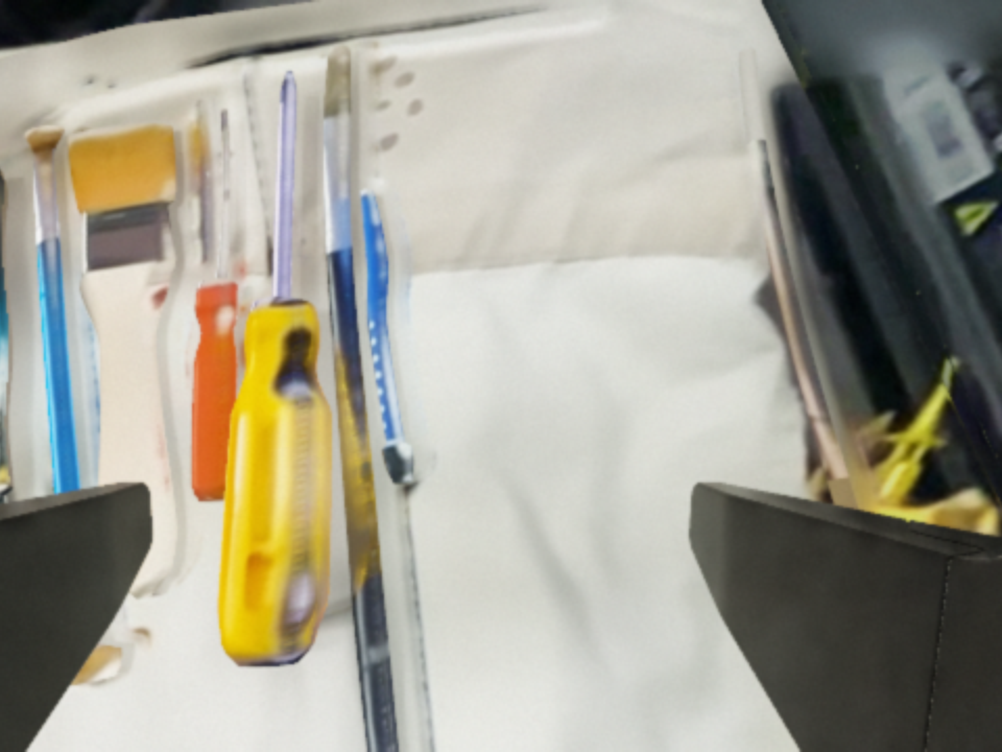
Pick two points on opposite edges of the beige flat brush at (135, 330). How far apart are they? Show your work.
Actual span ~ 14.5 cm
Edge pixels: (119, 125), (157, 586)
Apparent span = sqrt((157 - 119)**2 + (586 - 125)**2) = 463 px
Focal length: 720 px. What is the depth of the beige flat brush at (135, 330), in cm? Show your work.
Distance from the camera = focal length * actual span / apparent span = 720 * 14.5 / 463 = 22.5 cm
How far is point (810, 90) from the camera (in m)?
0.236
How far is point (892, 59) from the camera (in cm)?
23.4
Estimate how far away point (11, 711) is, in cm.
8.2
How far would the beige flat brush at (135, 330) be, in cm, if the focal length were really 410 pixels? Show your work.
Distance from the camera = focal length * actual span / apparent span = 410 * 14.5 / 463 = 12.8 cm
